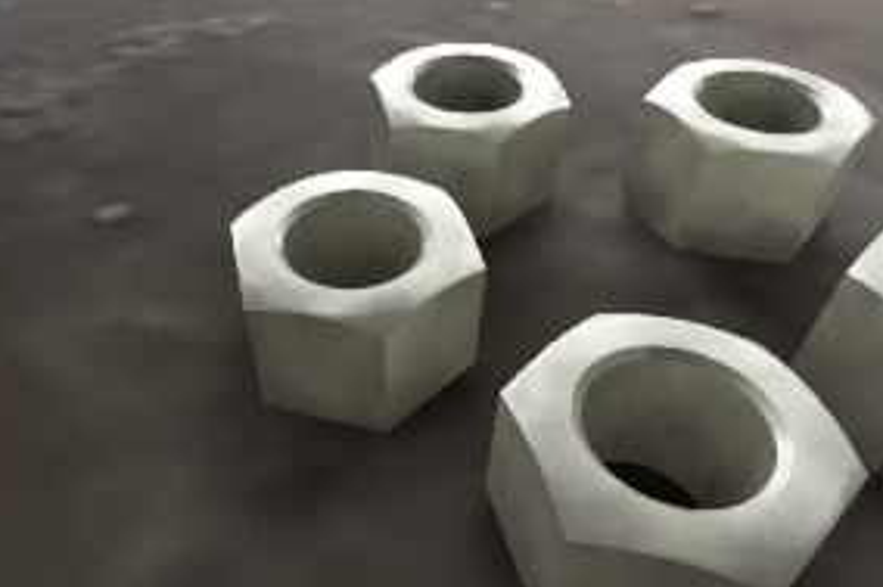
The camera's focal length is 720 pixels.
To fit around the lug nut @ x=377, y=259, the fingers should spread 2cm.
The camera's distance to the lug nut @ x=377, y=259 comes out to 7cm.
